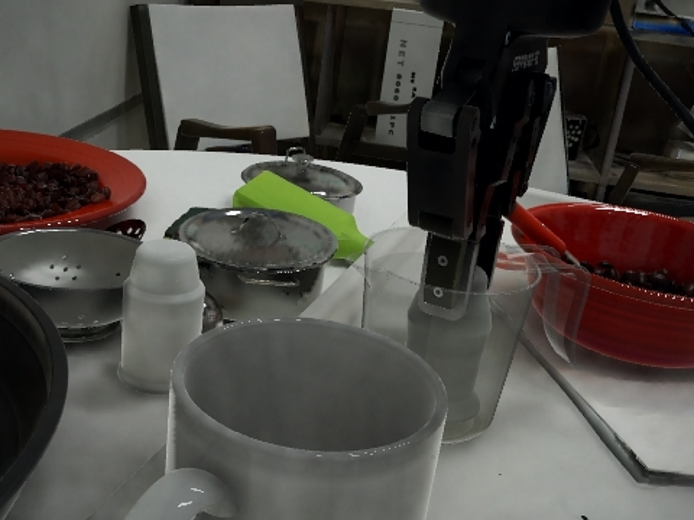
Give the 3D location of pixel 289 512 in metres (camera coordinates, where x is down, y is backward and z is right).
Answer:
(0.065, -0.220, -0.015)

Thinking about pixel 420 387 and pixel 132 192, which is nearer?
pixel 420 387

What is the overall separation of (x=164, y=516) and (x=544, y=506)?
0.692 ft

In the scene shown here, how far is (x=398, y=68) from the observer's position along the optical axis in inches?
77.17

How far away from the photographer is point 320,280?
52.3cm

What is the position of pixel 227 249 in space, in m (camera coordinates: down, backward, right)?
(-0.007, -0.512, -0.072)

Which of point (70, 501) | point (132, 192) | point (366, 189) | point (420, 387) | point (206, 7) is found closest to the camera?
point (420, 387)

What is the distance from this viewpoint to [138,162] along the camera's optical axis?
78.6cm

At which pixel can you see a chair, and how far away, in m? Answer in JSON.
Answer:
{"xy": [191, 94], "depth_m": 1.771}

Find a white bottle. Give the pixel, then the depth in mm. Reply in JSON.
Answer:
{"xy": [155, 311], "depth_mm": 402}

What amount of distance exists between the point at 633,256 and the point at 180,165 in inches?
16.37

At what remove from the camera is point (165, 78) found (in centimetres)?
171.2

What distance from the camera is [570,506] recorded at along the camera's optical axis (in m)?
0.370

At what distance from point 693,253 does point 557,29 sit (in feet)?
1.008

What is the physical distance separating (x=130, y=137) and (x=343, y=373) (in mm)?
1640

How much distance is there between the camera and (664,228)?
586 millimetres

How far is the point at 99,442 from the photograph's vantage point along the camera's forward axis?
1.233ft

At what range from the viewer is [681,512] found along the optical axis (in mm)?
377

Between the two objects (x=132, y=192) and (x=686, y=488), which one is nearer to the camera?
(x=686, y=488)
